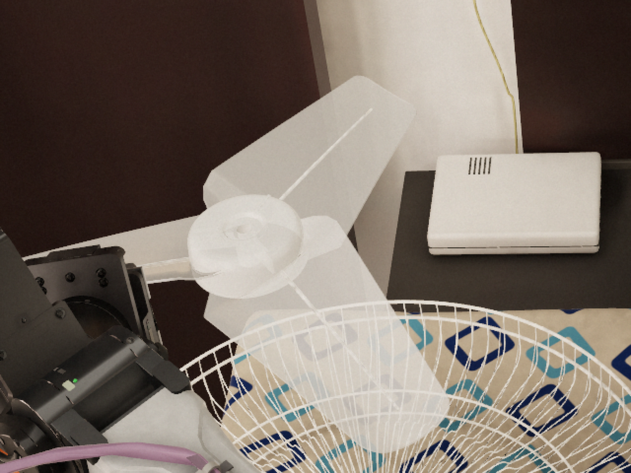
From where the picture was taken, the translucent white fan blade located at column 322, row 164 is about 1.25 metres away.
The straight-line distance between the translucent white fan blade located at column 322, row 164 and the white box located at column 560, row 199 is 0.62 metres.
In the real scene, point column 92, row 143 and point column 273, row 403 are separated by 0.44 metres, point to point.
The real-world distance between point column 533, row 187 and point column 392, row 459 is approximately 0.43 metres.
